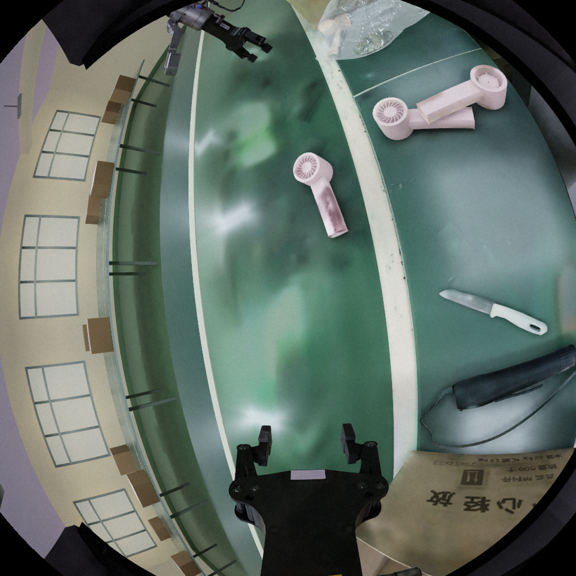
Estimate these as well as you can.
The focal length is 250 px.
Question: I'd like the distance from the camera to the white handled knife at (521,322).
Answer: 240 millimeters.

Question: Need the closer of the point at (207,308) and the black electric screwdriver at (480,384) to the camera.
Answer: The black electric screwdriver at (480,384).

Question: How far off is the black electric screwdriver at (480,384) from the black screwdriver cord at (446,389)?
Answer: 54 millimeters.

